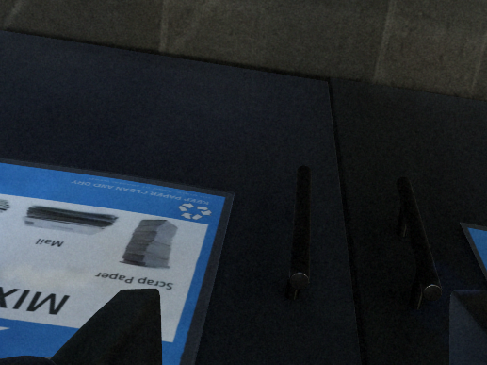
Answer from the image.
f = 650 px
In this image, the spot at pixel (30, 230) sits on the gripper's left.
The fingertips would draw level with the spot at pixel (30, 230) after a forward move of 0.298 m.
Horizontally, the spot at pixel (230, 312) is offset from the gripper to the left.
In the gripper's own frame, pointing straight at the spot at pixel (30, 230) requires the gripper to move down.
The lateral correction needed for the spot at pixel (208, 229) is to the left.
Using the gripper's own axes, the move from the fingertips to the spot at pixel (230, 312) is 0.043 m to the left, 0.080 m down and 0.255 m forward.
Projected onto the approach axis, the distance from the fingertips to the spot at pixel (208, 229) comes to 0.334 m.
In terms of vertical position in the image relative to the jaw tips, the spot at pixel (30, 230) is further up.
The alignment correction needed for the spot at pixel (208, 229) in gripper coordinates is 0.067 m to the left and 0.047 m down.
